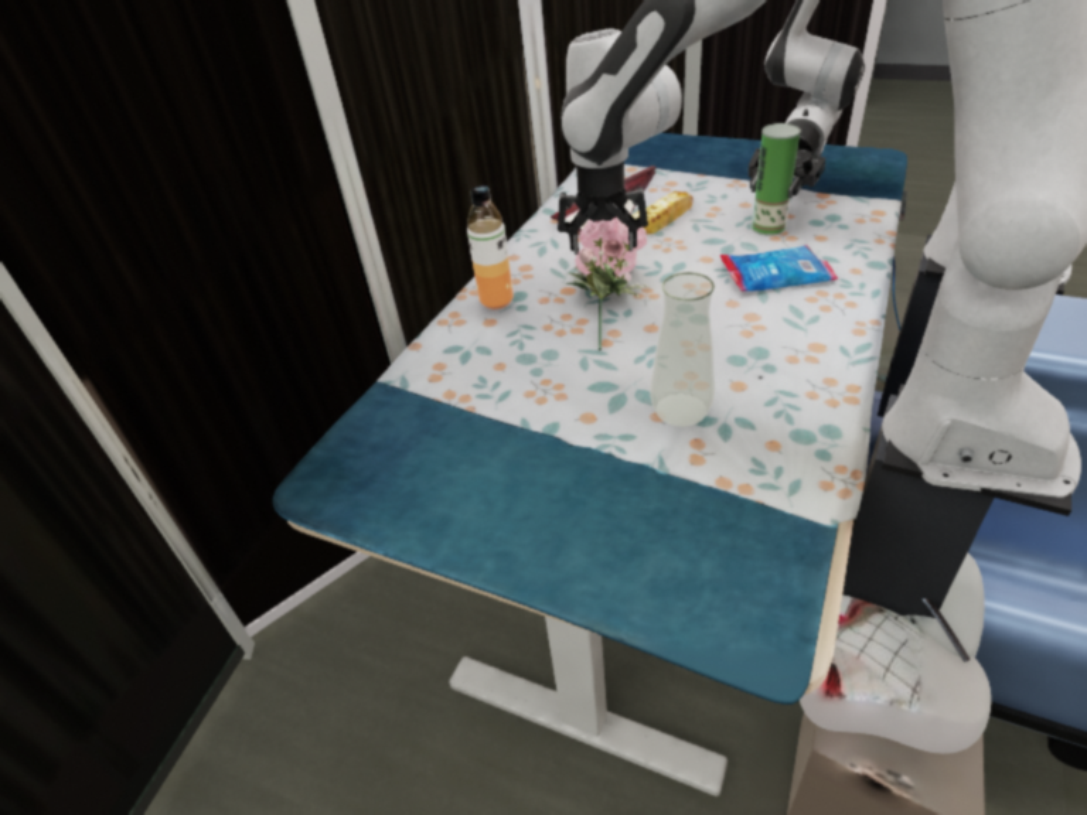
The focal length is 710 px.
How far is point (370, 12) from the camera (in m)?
1.665
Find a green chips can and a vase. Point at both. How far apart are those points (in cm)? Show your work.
Green chips can: pixel (773, 169), depth ≈ 129.4 cm
Vase: pixel (682, 304), depth ≈ 87.5 cm
Difference in the image plane ≈ 39.7 cm
Depth difference = 129.4 - 87.5 = 41.9 cm
Distance = sqrt(difference in the image plane^2 + depth difference^2) = sqrt(39.7^2 + 41.9^2) = 57.7 cm
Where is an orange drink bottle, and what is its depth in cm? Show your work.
Position in the image: (491, 244)
Opposite edges: (482, 206), (498, 309)
Size in pixels = sqrt((498 - 482)^2 + (309 - 206)^2) = 104 px
Physical size ≈ 18.5 cm
Depth = focal length * physical size / size in pixels = 710 * 18.5 / 104 = 126.3 cm
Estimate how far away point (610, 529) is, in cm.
87.1
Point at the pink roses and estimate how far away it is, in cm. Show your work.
Position in the image: (614, 263)
Opposite edges: (569, 273), (636, 292)
Size in pixels = sqrt((636 - 569)^2 + (292 - 273)^2) = 70 px
Physical size ≈ 12.6 cm
Depth = focal length * physical size / size in pixels = 710 * 12.6 / 70 = 127.8 cm
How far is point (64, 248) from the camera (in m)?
1.046
